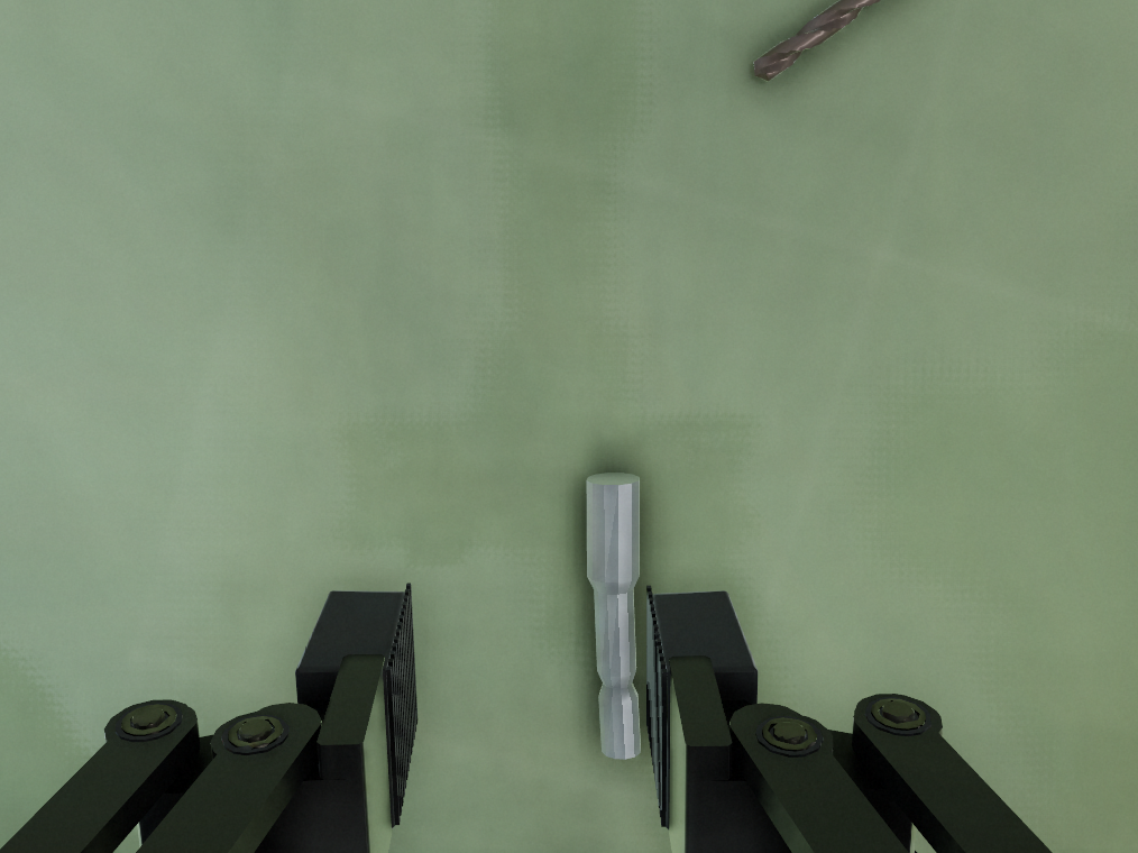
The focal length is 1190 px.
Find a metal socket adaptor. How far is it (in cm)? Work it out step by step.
Pixel: (613, 544)
Opposite edges: (613, 472), (614, 758)
Span in the image = sqrt((614 - 613)^2 + (758 - 472)^2) = 286 px
Real span ≈ 3.7 cm
Distance = focal length * real span / span in the image = 1190 * 3.7 / 286 = 15.4 cm
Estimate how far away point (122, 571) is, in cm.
16.0
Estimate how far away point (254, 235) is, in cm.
15.5
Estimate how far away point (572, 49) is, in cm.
15.3
